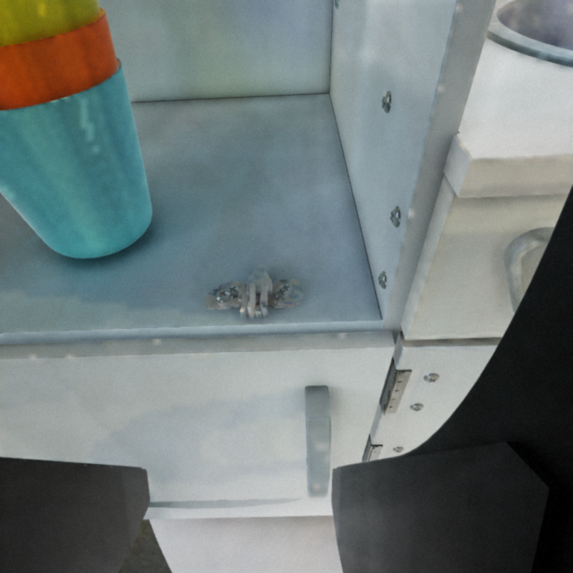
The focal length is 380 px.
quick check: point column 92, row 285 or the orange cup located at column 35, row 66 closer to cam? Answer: The orange cup located at column 35, row 66.
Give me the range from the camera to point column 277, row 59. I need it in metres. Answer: 0.336m.
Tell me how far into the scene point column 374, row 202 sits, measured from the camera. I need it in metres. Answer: 0.179m.
